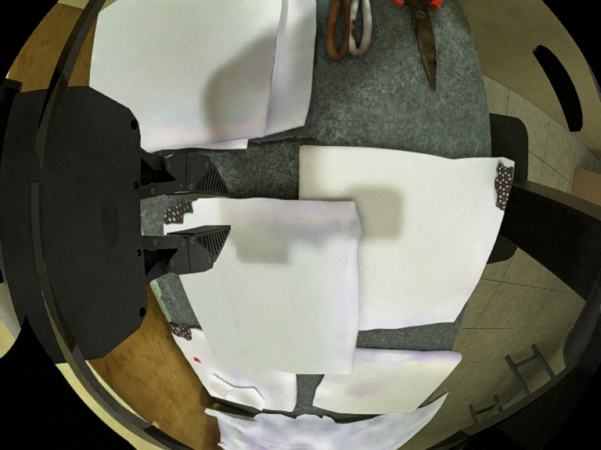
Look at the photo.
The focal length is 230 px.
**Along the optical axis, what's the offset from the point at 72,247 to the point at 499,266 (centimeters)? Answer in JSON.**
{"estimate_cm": 95.6}

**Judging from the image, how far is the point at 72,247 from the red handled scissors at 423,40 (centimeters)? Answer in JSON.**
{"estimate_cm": 31.2}

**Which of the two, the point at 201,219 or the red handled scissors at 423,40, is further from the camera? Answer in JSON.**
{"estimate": "point at 201,219"}

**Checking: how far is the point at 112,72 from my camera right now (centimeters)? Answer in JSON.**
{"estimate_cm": 16.5}

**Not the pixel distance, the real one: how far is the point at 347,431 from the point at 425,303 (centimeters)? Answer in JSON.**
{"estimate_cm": 41.7}

